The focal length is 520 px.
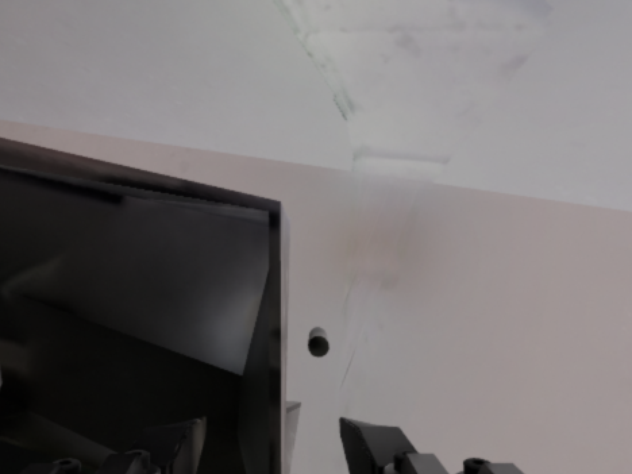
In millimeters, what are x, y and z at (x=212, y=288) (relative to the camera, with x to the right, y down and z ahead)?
(-41, 20, 204)

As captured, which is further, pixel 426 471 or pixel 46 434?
pixel 46 434

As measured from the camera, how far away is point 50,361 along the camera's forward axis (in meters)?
0.212

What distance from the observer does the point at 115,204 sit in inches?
7.29

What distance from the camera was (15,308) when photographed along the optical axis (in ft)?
0.697

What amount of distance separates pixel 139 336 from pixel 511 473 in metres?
0.170

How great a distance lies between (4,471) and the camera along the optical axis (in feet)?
1.802

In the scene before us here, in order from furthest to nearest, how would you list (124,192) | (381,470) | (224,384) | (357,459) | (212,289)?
(224,384) > (212,289) > (124,192) > (357,459) > (381,470)

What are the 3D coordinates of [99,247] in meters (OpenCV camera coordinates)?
(-0.085, 0.004, 0.197)

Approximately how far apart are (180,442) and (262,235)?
0.264 ft

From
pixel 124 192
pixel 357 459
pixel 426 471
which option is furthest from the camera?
pixel 124 192

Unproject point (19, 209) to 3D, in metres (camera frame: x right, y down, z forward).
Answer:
(-0.113, -0.010, 0.189)

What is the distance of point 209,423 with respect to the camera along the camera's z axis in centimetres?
22.4

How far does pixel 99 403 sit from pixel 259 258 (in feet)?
0.310

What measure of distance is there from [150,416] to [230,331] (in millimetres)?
50

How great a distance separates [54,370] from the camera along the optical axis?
0.212 meters

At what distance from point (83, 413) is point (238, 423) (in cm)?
6.4

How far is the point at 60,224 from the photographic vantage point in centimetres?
19.2

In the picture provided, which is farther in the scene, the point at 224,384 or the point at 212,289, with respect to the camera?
the point at 224,384

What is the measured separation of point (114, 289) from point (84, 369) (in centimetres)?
3.8

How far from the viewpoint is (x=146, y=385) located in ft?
0.723

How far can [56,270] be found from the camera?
8.07 inches

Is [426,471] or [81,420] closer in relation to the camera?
[426,471]
